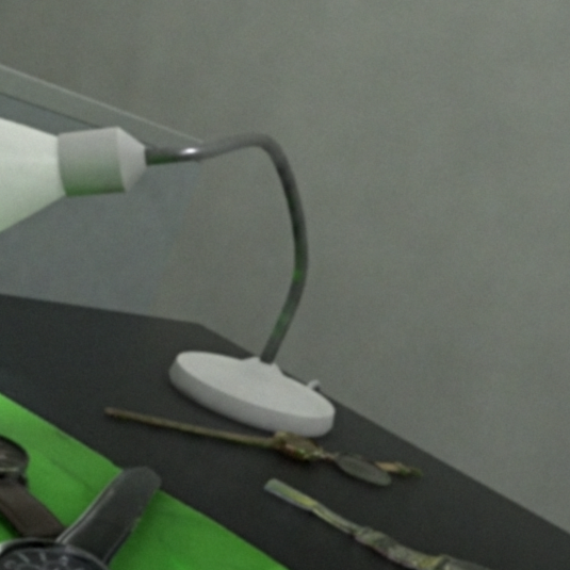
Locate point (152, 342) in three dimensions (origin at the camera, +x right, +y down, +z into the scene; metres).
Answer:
(-0.101, 0.044, 0.750)

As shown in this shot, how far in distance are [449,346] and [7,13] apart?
4.343 feet

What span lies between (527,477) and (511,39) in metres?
0.580

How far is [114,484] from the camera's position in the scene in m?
0.425

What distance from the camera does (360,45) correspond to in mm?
1400

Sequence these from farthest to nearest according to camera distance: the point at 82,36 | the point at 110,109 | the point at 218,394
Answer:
the point at 82,36 → the point at 110,109 → the point at 218,394

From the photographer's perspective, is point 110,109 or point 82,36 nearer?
point 110,109

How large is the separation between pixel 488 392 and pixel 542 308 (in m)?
0.129

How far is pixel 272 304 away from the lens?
1.438 metres

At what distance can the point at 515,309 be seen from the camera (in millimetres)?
1170

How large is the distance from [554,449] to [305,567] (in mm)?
758

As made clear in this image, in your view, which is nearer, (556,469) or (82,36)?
(556,469)

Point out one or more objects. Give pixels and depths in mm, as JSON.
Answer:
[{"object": "gold watch", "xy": [302, 449], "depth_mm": 574}]

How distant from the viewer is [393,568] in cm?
45.9

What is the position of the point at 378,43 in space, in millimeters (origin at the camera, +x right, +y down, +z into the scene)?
(142, -365, 1378)

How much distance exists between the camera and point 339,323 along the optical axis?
53.13 inches

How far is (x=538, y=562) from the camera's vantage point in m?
0.542

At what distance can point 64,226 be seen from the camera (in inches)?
32.05
